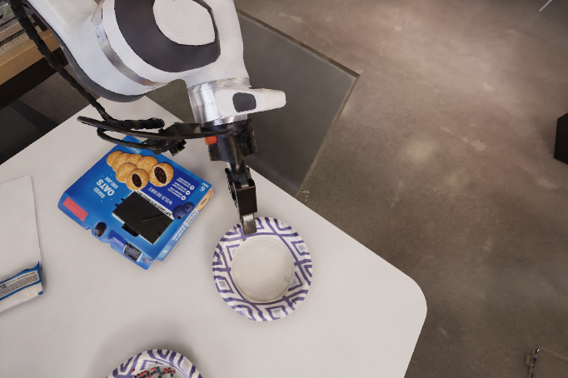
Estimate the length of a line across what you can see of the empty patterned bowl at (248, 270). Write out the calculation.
True size ≈ 15.2 cm
Opposite edges: (226, 232), (299, 305)
Size in pixels = √((299 - 226)² + (305 - 232)²) = 103 px
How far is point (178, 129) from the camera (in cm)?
27.4
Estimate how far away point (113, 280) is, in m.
0.384
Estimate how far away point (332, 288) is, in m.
0.394
